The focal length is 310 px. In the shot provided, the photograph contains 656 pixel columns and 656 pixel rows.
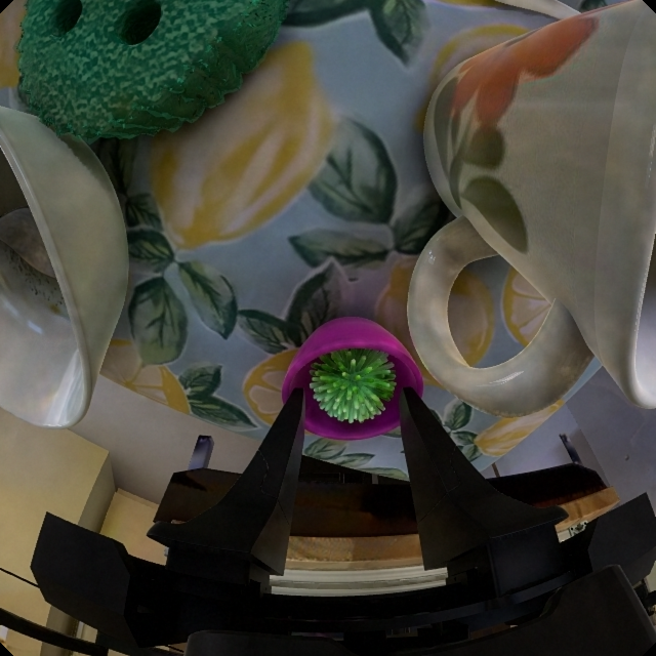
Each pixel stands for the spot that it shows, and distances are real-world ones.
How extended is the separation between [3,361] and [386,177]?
21.4cm

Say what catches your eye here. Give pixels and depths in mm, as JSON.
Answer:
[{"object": "green spiky ball", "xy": [360, 386], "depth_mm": 127}]

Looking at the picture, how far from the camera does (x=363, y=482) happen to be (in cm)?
148.3

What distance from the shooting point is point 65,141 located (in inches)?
2.53

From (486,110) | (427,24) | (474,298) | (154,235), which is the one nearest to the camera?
(486,110)

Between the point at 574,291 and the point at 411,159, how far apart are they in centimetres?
8.7

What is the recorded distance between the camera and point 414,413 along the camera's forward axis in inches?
4.27

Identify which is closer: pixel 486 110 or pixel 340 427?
pixel 486 110

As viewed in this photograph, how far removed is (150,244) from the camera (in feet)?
0.389

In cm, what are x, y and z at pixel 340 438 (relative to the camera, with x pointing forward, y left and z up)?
(14.1, -0.6, -5.2)

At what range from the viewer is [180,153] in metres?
0.100

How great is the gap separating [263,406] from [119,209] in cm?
13.2

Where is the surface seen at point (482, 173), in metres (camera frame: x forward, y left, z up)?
(0.059, -0.035, 0.035)

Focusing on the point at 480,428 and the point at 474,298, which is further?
the point at 480,428

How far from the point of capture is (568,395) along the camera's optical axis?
0.591 ft

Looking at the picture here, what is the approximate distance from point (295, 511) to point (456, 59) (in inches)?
15.95

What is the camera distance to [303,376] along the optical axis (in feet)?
0.477

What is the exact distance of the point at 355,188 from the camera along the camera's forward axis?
11.1 centimetres
